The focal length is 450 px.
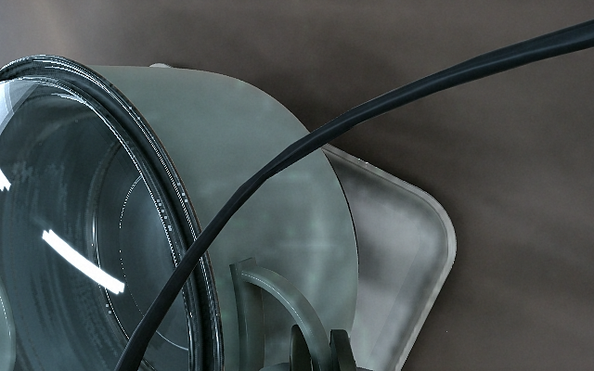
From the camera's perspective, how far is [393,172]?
289 millimetres

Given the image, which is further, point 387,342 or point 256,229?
point 387,342

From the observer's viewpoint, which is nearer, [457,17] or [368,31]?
[457,17]

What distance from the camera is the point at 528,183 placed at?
0.244m

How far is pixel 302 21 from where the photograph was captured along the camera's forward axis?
313 mm

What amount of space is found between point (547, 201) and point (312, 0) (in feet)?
0.637

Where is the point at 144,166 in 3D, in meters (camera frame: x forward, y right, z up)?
(0.178, -0.061, 0.008)

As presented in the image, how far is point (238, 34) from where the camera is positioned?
0.347 metres

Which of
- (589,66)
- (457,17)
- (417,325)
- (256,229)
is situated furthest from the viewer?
(417,325)

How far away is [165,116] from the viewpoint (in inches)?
7.61

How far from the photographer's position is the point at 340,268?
0.235m

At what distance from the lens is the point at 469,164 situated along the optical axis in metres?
0.261

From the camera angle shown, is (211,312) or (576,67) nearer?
(211,312)

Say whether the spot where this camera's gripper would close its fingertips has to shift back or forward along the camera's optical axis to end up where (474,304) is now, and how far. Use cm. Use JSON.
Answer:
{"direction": "forward", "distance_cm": 8.5}

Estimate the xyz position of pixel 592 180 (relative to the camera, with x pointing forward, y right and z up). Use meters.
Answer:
(0.227, 0.150, 0.003)

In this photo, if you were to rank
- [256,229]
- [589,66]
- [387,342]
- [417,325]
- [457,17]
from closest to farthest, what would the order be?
[256,229], [589,66], [457,17], [417,325], [387,342]

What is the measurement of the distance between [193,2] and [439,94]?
0.222m

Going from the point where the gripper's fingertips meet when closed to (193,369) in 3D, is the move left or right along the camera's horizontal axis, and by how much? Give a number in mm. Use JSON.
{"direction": "left", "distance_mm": 47}

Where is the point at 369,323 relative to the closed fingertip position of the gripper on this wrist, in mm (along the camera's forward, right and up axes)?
(125, 43, -29)

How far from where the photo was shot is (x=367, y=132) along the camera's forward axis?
0.296 metres

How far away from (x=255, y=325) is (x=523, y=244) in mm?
161

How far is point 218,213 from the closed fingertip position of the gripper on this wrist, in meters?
0.099

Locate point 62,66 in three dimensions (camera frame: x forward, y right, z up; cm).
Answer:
(20.6, -10.8, 5.5)

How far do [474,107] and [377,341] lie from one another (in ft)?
0.551

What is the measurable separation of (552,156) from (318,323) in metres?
0.160

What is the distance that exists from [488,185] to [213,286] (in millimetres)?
171

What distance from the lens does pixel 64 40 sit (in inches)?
19.26
